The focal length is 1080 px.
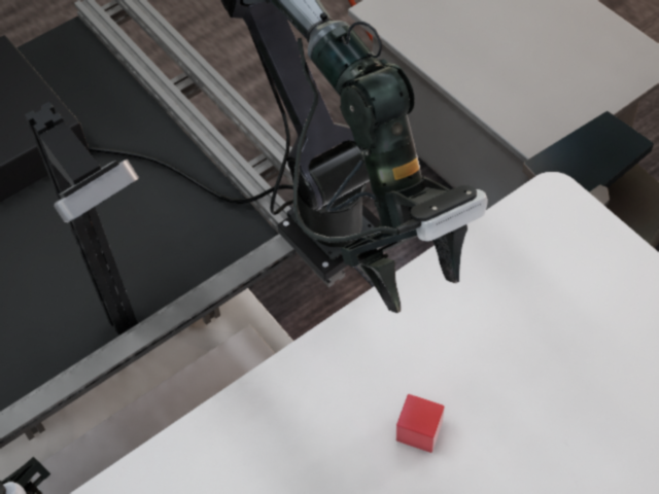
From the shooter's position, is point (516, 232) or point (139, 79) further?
point (139, 79)

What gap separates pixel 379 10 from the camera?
2.25 m

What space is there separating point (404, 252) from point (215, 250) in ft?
3.23

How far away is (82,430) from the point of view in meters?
1.73

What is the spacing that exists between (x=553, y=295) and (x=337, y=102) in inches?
52.36

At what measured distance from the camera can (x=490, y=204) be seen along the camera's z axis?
2.31 m

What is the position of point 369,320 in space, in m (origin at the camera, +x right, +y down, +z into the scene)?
(0.055, 0.103, 1.510)

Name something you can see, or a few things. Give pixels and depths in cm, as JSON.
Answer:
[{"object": "red cube", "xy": [420, 435], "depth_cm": 136.4}, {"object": "wire", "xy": [119, 152], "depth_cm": 164.9}]

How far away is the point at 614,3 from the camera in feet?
9.53

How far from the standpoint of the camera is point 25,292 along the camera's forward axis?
4.987 feet

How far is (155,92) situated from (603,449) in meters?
0.86

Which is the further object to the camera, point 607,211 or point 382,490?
point 607,211

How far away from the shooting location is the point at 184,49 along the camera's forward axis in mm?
1751

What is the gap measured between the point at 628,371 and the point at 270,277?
1140 millimetres

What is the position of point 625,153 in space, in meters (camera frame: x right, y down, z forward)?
(0.550, -0.173, 2.010)

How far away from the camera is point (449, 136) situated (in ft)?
7.53

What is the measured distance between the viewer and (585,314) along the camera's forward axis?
1.50 metres

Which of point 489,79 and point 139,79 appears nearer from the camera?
point 139,79
